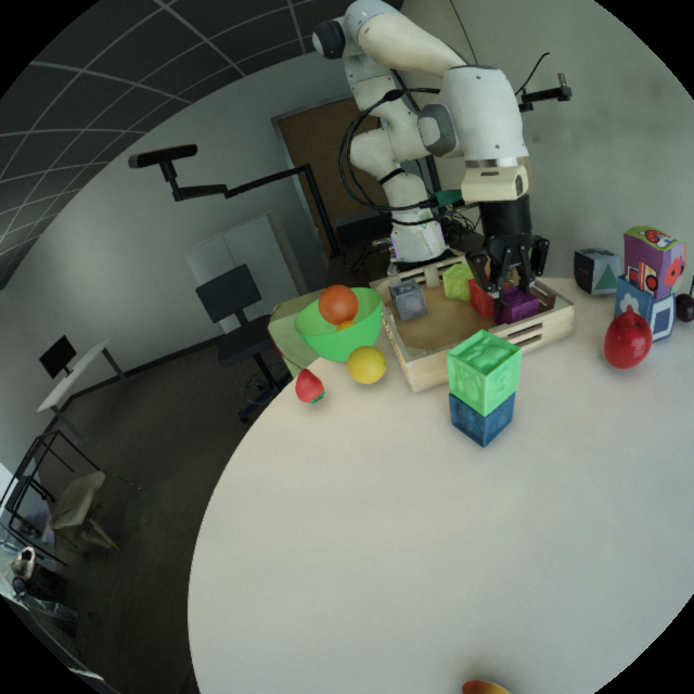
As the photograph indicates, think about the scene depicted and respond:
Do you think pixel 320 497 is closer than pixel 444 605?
No

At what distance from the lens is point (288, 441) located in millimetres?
390

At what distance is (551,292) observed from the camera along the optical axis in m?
0.386

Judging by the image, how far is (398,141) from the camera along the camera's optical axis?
0.604 meters

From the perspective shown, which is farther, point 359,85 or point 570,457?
point 359,85

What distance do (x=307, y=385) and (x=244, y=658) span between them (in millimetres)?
358

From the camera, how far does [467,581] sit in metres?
0.181

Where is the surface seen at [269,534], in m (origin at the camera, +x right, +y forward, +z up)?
(-0.087, 0.277, -0.211)

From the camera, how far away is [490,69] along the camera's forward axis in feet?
0.650

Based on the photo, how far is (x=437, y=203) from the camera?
0.395m

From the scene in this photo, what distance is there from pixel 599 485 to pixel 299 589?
315 mm

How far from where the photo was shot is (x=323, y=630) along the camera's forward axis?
6.88 inches

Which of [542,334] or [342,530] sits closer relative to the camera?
[342,530]

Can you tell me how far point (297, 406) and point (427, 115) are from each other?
46.9 centimetres

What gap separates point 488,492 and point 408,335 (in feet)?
1.009

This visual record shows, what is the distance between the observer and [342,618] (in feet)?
0.599

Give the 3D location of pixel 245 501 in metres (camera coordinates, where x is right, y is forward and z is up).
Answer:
(-0.129, 0.322, -0.196)

